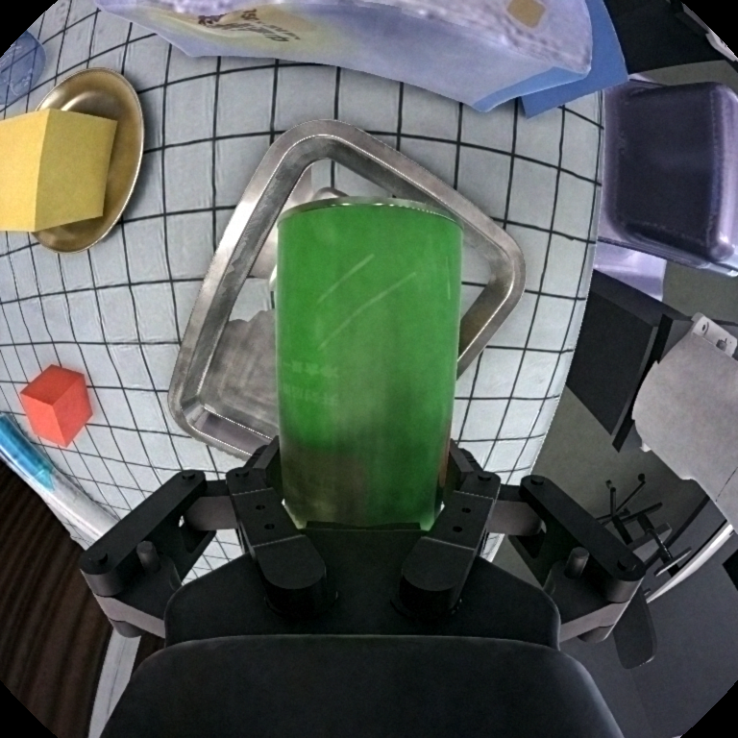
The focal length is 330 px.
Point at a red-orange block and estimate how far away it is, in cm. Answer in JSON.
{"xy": [59, 409], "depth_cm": 19.2}
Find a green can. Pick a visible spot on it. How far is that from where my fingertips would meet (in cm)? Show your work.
Where the fingertips would meet: pixel (363, 457), depth: about 15.0 cm
Green can: pixel (372, 379), depth: about 9.1 cm
Ahead = object depth - fingertip depth = 9.1 - 15.0 = -5.9 cm
Right of the fingertips: about 0.3 cm
Down from the fingertips: about -3.8 cm
Total distance = sqrt(ahead^2 + right^2 + down^2) = sqrt((-5.9)^2 + 0.3^2 + (-3.8)^2) = 7.0 cm
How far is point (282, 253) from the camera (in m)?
0.10
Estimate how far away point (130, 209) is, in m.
0.17
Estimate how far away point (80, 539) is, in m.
0.37
